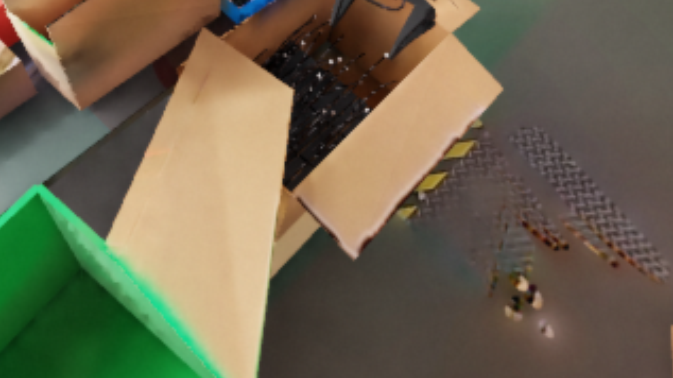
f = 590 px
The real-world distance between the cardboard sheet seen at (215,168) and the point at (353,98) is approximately three hundred ninety-one millimetres.
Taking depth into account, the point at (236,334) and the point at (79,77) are four hundred forty-eight millimetres apart.
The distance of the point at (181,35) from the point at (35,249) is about four hundred thirty-seven millimetres.
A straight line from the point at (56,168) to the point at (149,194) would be one hundred sixty-four millimetres long.
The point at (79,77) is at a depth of eight hundred seventy-two millimetres.
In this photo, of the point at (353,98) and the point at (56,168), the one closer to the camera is the point at (56,168).
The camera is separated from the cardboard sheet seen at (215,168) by nine hundred nineteen millimetres.
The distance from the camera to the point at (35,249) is nine hundred eighty-four millimetres.
